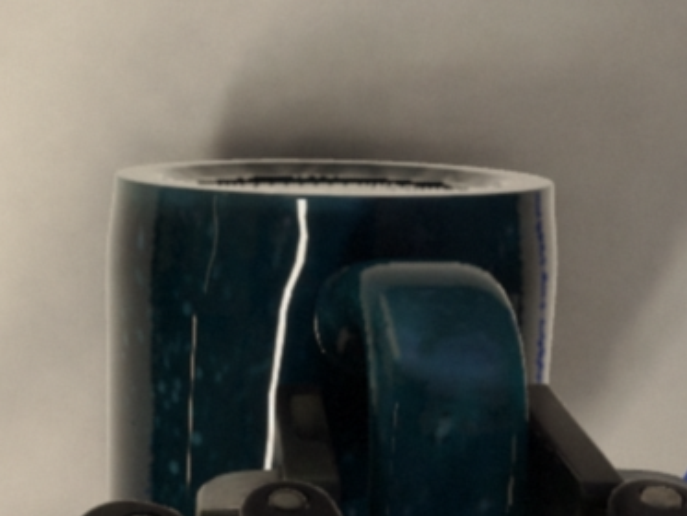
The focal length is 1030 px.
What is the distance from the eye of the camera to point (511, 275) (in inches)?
7.63

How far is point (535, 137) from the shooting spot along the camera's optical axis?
27.6cm

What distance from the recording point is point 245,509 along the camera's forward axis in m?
0.125

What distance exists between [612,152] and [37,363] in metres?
0.163

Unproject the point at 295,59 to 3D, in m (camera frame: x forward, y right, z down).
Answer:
(0.264, -0.012, -0.050)

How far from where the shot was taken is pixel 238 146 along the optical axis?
0.878 feet

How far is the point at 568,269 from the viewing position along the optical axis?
11.20 inches

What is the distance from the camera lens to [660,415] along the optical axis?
29.7 cm

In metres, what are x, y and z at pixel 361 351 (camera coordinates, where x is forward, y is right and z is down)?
(0.177, 0.003, 0.016)

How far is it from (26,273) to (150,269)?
0.297 feet

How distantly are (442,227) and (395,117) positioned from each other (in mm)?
92

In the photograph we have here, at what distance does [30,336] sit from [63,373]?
1.4cm

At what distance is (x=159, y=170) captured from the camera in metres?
0.225

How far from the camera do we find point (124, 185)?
202 mm

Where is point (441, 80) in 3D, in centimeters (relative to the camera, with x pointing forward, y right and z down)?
(27.0, 2.4, -4.5)

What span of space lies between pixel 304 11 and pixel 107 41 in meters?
0.050

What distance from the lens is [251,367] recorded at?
0.601 feet
